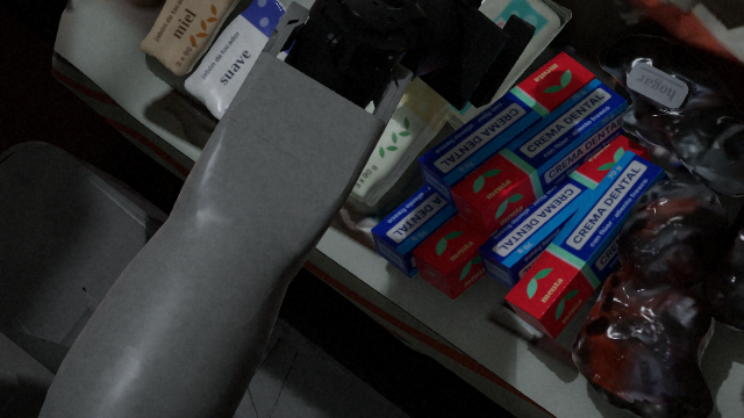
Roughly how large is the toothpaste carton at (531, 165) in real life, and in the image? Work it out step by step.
Actual size ≈ 14.7 cm
Opposite edges: (464, 217), (621, 96)
Apparent size = sqrt((621 - 464)^2 + (217 - 96)^2) = 198 px
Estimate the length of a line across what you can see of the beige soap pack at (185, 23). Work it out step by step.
Actual size ≈ 4.5 cm
Opposite edges: (162, 8), (212, 41)
Apparent size = sqrt((212 - 162)^2 + (41 - 8)^2) = 60 px
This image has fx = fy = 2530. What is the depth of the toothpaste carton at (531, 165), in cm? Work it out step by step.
Depth = focal length * actual size / apparent size = 2530 * 14.7 / 198 = 187.8 cm
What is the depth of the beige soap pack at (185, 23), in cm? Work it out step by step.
Depth = focal length * actual size / apparent size = 2530 * 4.5 / 60 = 189.8 cm
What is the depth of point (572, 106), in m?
1.856
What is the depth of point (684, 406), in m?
1.778
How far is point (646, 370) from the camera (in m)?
1.779
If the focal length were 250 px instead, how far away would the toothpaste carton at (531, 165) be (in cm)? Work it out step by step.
Depth = focal length * actual size / apparent size = 250 * 14.7 / 198 = 18.6 cm
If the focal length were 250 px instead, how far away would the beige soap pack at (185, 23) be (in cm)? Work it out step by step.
Depth = focal length * actual size / apparent size = 250 * 4.5 / 60 = 18.8 cm
